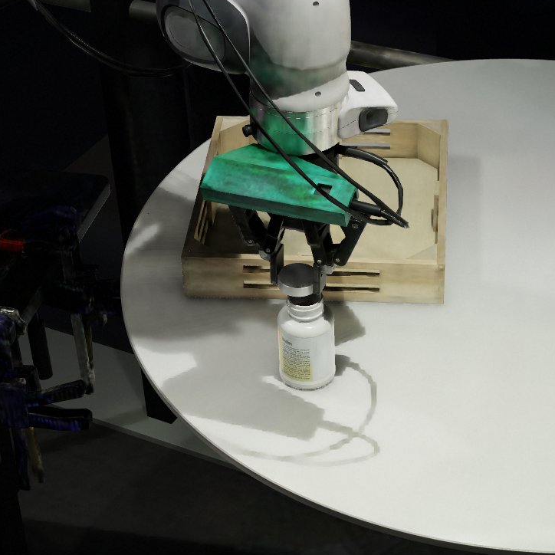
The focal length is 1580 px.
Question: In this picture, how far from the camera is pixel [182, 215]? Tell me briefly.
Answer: It's 186cm away.

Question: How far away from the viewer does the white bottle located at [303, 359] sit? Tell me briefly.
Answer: It's about 157cm away.

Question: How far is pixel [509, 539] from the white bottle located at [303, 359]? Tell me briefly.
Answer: ~28cm

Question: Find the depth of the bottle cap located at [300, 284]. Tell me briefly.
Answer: I'd say 154cm.

